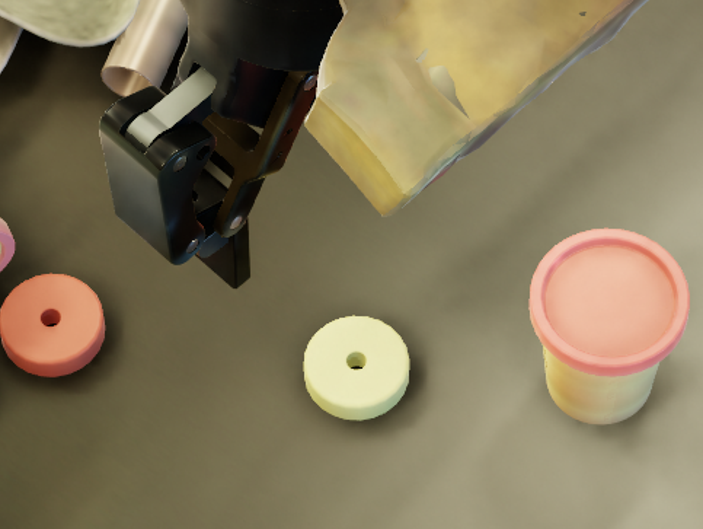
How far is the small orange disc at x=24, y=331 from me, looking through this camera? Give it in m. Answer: 1.21m
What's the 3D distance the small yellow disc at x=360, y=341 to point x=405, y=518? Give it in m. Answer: 0.07m
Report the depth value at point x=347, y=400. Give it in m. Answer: 1.19m
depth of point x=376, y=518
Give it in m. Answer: 1.18m
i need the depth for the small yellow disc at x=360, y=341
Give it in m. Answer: 1.20m
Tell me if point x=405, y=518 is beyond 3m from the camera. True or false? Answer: false
